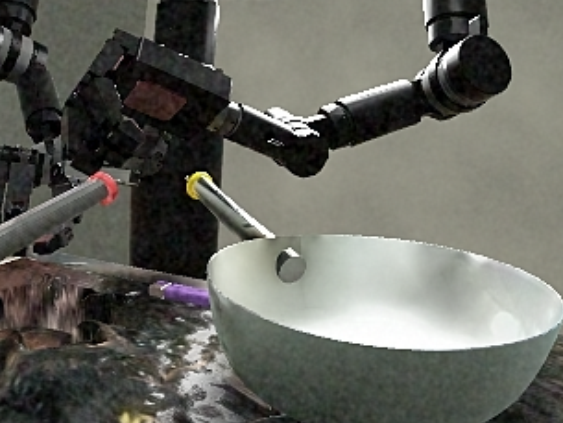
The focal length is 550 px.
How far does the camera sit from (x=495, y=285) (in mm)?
435

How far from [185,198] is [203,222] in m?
0.058

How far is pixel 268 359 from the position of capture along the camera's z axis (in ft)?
0.953

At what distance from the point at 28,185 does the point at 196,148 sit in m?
0.387

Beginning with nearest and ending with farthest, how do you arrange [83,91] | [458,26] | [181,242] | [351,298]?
[351,298] → [83,91] → [458,26] → [181,242]

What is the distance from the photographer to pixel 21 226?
39.5cm

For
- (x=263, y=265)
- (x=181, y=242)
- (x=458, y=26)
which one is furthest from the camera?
(x=181, y=242)

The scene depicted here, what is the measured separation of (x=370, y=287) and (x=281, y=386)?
0.222 m

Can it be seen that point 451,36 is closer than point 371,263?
No

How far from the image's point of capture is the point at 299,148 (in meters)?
0.769

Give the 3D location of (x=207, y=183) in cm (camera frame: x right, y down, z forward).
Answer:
(-8.1, -3.0, 60.0)

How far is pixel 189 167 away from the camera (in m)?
0.924

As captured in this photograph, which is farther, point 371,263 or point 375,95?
point 375,95

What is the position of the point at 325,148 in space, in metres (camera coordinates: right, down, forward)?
(0.063, -0.090, 0.786)

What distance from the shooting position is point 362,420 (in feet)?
0.912

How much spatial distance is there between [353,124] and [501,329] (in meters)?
0.477

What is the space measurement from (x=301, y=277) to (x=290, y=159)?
314mm

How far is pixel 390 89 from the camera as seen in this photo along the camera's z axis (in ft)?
2.774

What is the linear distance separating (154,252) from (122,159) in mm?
385

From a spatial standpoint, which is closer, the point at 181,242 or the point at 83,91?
the point at 83,91

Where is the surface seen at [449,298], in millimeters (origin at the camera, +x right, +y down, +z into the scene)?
(148, 76, 469)

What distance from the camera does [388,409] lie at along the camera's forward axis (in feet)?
0.884

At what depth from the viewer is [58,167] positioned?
0.689 metres
